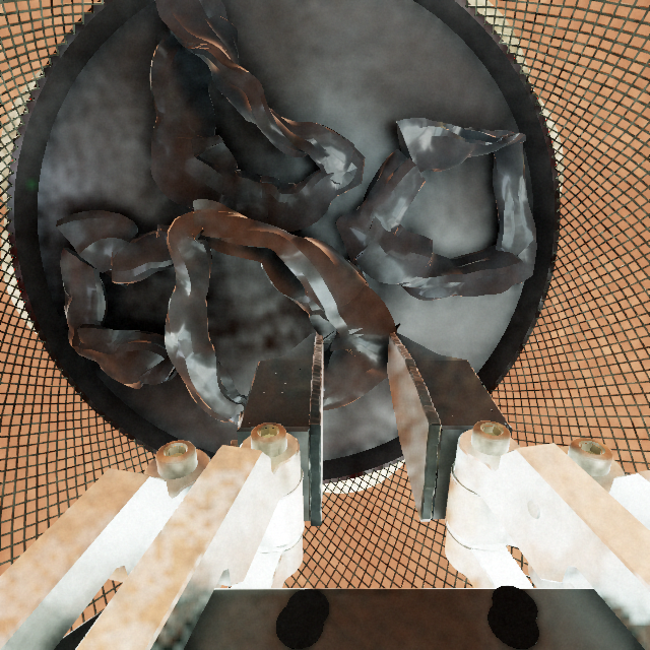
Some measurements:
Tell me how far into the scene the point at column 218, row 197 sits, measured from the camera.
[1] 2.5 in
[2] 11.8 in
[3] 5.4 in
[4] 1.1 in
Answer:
3
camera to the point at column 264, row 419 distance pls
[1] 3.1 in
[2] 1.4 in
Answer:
1
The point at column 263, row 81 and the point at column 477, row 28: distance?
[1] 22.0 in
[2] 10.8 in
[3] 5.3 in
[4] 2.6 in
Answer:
4
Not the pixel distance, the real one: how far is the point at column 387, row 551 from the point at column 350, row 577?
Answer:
0.6 in
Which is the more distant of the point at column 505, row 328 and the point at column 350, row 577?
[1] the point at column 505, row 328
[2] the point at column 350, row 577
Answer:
1
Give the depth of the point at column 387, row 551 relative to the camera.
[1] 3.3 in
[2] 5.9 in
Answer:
2
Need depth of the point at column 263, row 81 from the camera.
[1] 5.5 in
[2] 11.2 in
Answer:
1
